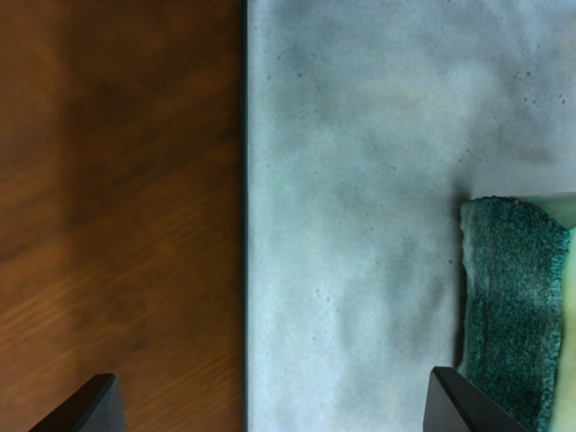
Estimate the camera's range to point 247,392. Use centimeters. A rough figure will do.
16 centimeters
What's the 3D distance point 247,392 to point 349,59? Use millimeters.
108 millimeters
